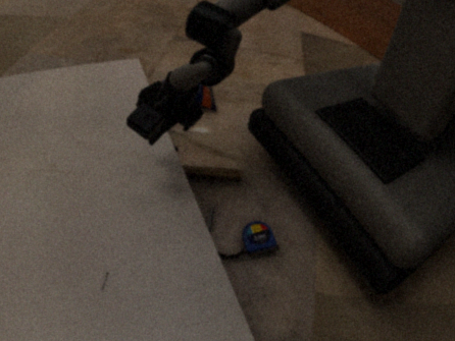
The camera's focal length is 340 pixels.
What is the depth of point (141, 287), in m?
0.445
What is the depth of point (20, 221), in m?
0.522
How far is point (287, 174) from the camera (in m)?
0.669
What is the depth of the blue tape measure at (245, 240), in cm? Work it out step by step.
Actual size ≈ 5.3 cm
Edge pixels: (243, 228), (249, 256)
Size in pixels = √((249 − 243)² + (256 − 228)²) = 29 px
Distance from the camera = focal length × actual size / size in pixels = 340 × 5.3 / 29 = 62.1 cm
